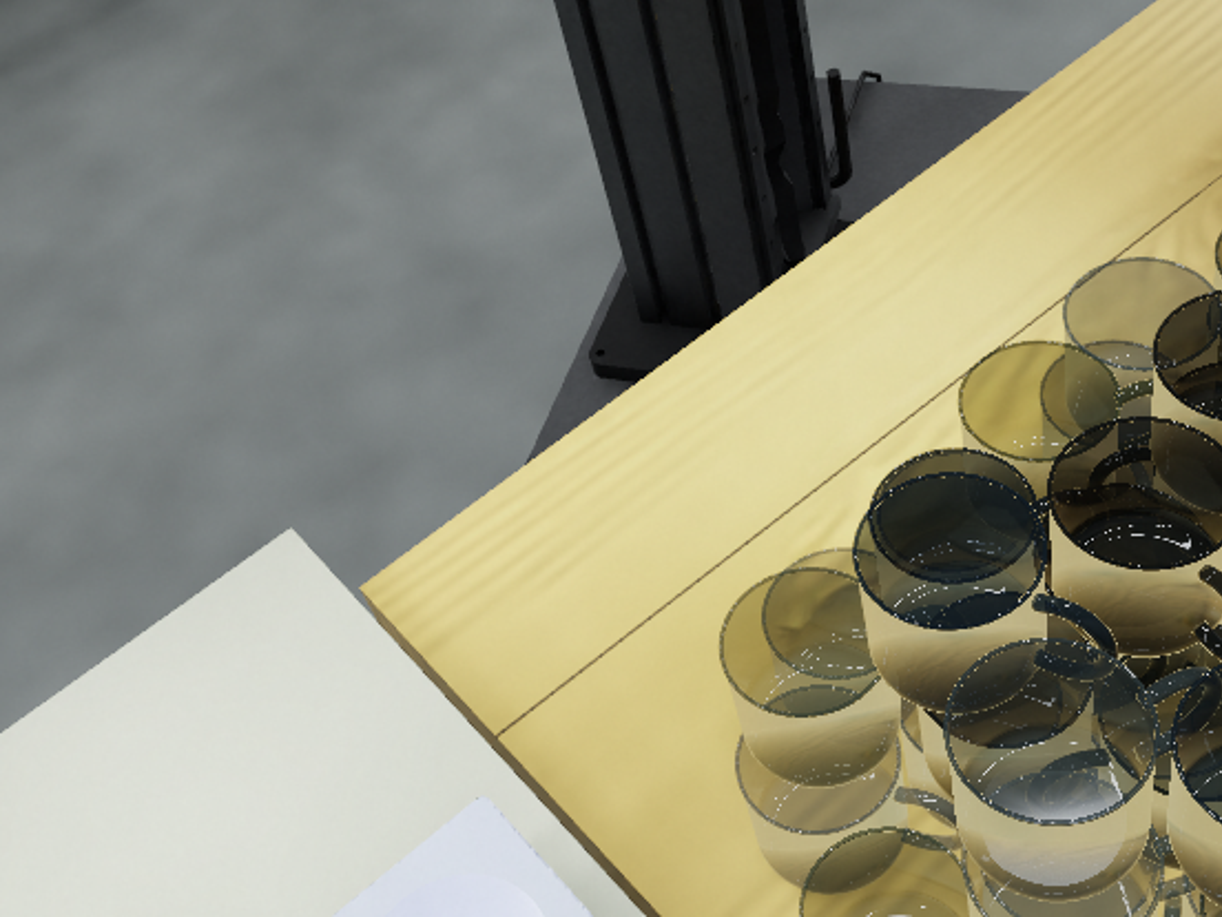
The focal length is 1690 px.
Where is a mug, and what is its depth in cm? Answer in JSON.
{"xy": [1061, 723], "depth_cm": 48.2}
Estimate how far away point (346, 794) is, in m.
0.580
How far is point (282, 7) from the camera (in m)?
2.336
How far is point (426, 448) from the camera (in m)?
1.747
